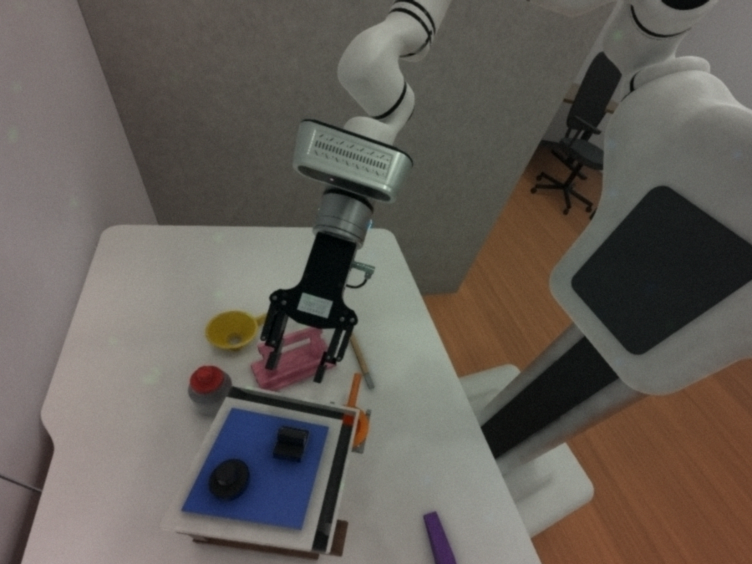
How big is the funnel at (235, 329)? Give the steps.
Real size ~ 6.6 cm
Edges: (234, 351), (237, 310)
Size in the image = sqrt((237 - 234)**2 + (351 - 310)**2) = 41 px
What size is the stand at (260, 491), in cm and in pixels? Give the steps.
Real size ~ 18.2 cm
Edges: (249, 551), (279, 392)
Size in the image = sqrt((279 - 249)**2 + (551 - 392)**2) = 162 px
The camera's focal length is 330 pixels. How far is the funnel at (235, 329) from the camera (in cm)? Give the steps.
Depth = focal length * real size / size in the image = 330 * 6.6 / 41 = 53.1 cm
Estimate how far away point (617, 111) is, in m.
0.379
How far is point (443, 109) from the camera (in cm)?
104.5
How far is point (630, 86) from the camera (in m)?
0.373
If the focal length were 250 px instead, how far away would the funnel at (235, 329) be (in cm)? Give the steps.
Depth = focal length * real size / size in the image = 250 * 6.6 / 41 = 40.2 cm
